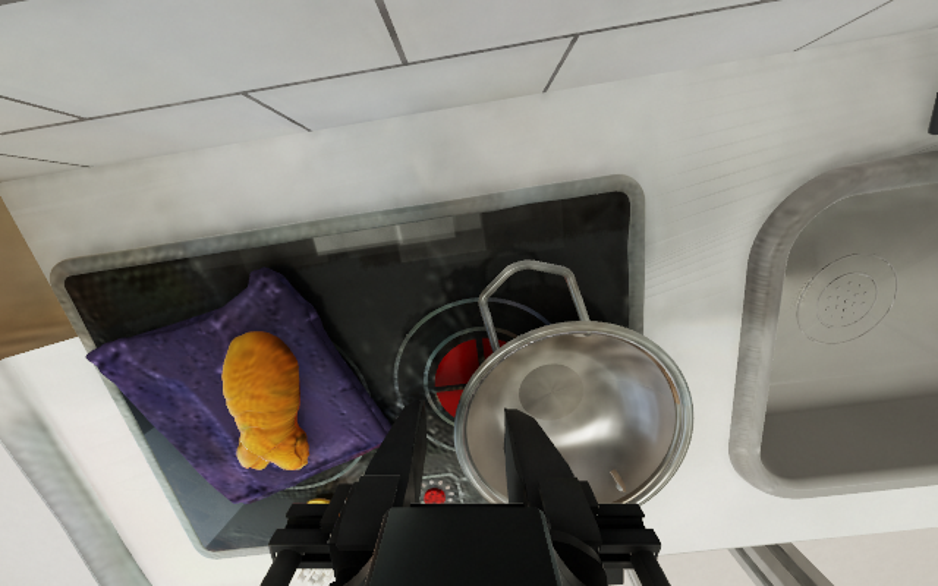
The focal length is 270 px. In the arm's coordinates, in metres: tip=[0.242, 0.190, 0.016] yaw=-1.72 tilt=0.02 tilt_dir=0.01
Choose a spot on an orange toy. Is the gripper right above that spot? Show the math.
Orange toy: at (251, 372)
Going straight down, the gripper lands at: (467, 414)
Offset right in the picture ≈ -0.091 m
Offset up in the picture ≈ 0.020 m
Picture right, in the arm's axes = (cos(yaw), sin(yaw)) = (cos(-1.72), sin(-1.72)) = (-0.149, -0.989)
Picture up, in the arm's axes = (-sin(yaw), cos(yaw)) = (0.989, -0.149)
Move = offset right × picture right + offset up × picture up = -0.091 × (-0.149, -0.989) + 0.020 × (0.989, -0.149) = (0.033, 0.087) m
Goal = tip + move = (0.242, 0.190) + (0.033, 0.087) = (0.275, 0.277) m
Distance to move = √(0.033² + 0.087²) = 0.093 m
Lined up (within 0.02 m)? 0.093 ≥ 0.02, so no
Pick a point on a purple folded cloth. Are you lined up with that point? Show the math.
Purple folded cloth: at (173, 397)
Going straight down, the gripper lands at: (467, 414)
Offset right in the picture ≈ -0.142 m
Offset up in the picture ≈ -0.001 m
Picture right, in the arm's axes = (cos(yaw), sin(yaw)) = (cos(-1.72), sin(-1.72)) = (-0.149, -0.989)
Picture up, in the arm's axes = (-sin(yaw), cos(yaw)) = (0.989, -0.149)
Move = offset right × picture right + offset up × picture up = -0.142 × (-0.149, -0.989) + (-0.001) × (0.989, -0.149) = (0.020, 0.141) m
Goal = tip + move = (0.242, 0.190) + (0.020, 0.141) = (0.262, 0.331) m
Distance to move = √(0.020² + 0.141²) = 0.142 m
Lined up (within 0.02 m)? 0.142 ≥ 0.02, so no
